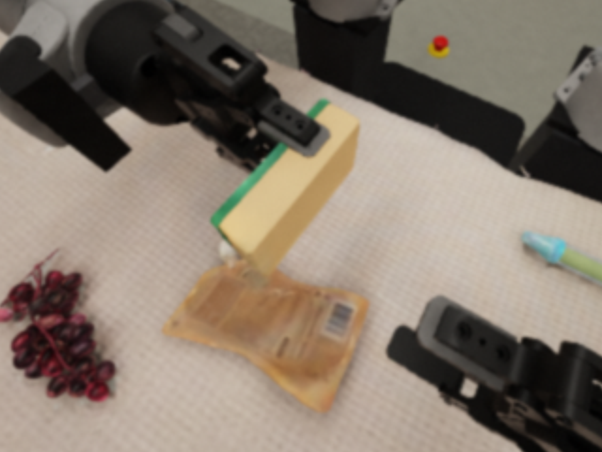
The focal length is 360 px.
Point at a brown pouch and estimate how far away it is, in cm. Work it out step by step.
Location: (249, 302)
Edges: (197, 282), (350, 359)
Apparent size = √((350 − 197)² + (359 − 282)²) = 171 px
Real size ≈ 18.6 cm
Depth = focal length × real size ÷ apparent size = 360 × 18.6 ÷ 171 = 39.2 cm
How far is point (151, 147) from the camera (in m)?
0.492
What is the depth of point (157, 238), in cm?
43.0
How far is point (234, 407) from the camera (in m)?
0.350
